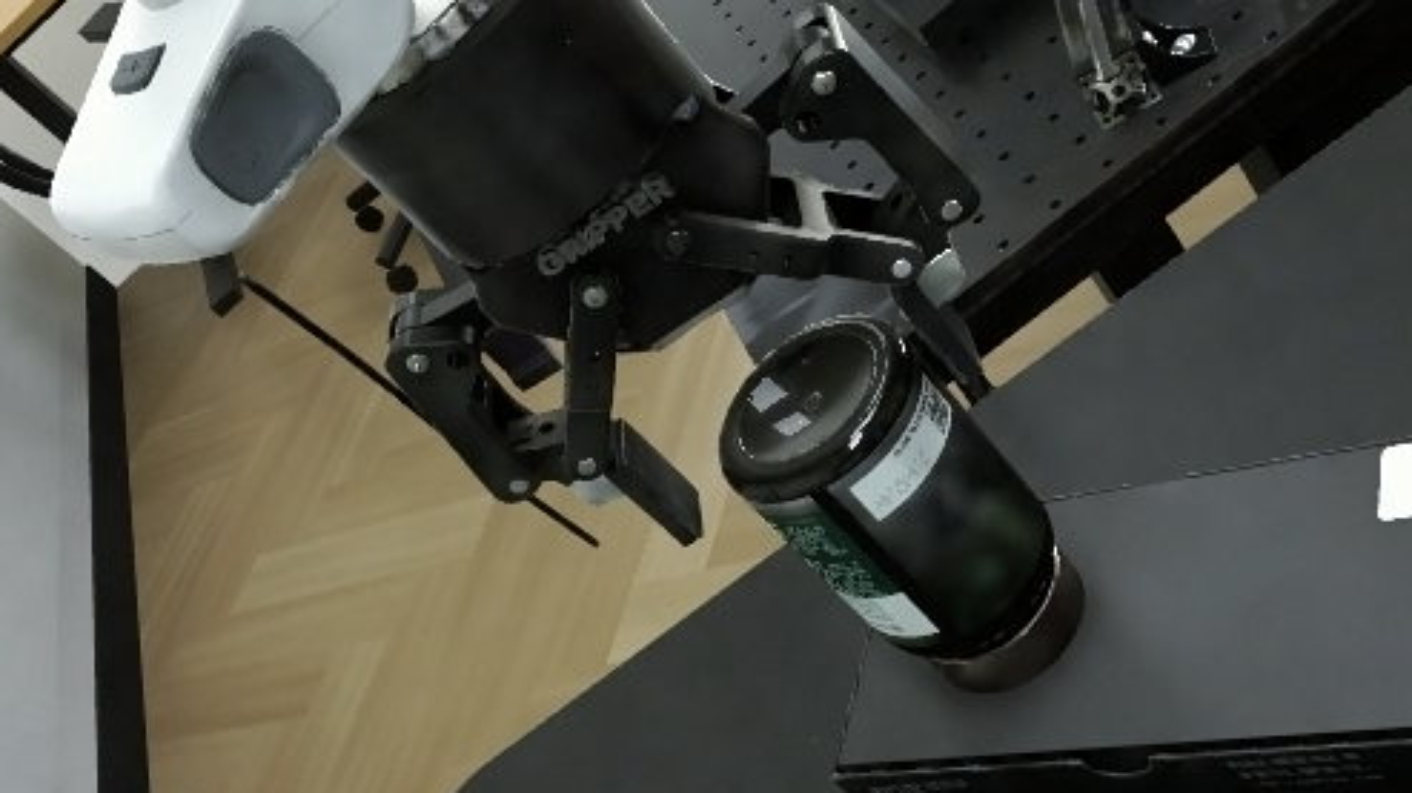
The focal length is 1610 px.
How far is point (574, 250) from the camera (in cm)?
39.0
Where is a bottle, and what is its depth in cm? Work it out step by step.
Location: (880, 482)
Opposite edges: (764, 359), (1022, 616)
Span in pixels = √((1022 − 764)² + (616 − 359)²) = 364 px
Real span ≈ 10.5 cm
Distance = focal length × real span / span in pixels = 1610 × 10.5 / 364 = 46.4 cm
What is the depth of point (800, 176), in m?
0.414
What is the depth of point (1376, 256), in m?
0.617
